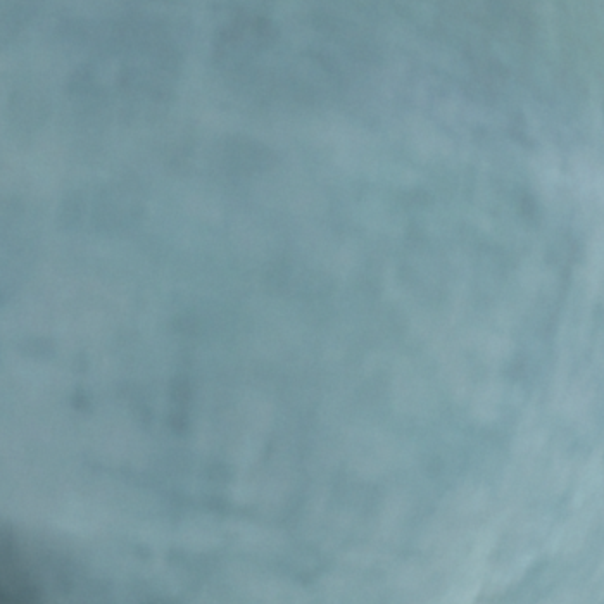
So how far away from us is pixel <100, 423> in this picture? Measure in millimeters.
87 mm.
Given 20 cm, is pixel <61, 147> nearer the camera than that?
Yes.
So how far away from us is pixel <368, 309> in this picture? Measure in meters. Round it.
0.09 m.
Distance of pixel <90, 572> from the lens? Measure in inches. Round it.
4 in.
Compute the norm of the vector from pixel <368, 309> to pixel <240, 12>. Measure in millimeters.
59 mm.
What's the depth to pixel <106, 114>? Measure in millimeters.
80 mm.
